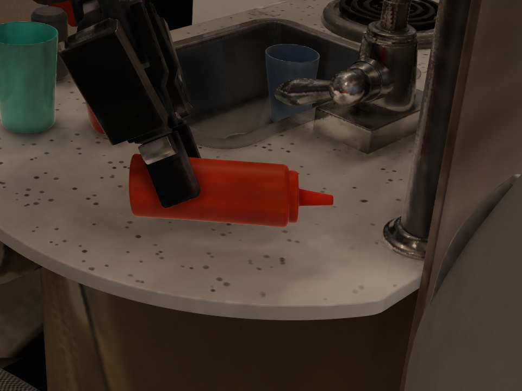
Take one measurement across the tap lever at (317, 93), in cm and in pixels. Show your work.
Physical size ≈ 7.2 cm
Edges: (282, 102), (379, 78)
Size in pixels = √((379 − 282)² + (102 − 78)²) = 100 px
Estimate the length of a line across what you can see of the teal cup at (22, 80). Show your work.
Physical size ≈ 7.9 cm
Edges: (22, 21), (22, 133)
Size in pixels = 133 − 21 = 112 px
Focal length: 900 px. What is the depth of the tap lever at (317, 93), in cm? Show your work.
Depth = focal length × physical size ÷ size in pixels = 900 × 7.2 ÷ 100 = 64.8 cm
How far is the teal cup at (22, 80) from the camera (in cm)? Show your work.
Depth = focal length × physical size ÷ size in pixels = 900 × 7.9 ÷ 112 = 63.5 cm
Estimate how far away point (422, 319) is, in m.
0.304
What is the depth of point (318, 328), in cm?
57.8
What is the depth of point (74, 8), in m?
0.447
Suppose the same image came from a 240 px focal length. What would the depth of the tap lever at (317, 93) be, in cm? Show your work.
Depth = focal length × physical size ÷ size in pixels = 240 × 7.2 ÷ 100 = 17.3 cm
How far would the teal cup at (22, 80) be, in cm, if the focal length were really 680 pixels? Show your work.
Depth = focal length × physical size ÷ size in pixels = 680 × 7.9 ÷ 112 = 48.0 cm
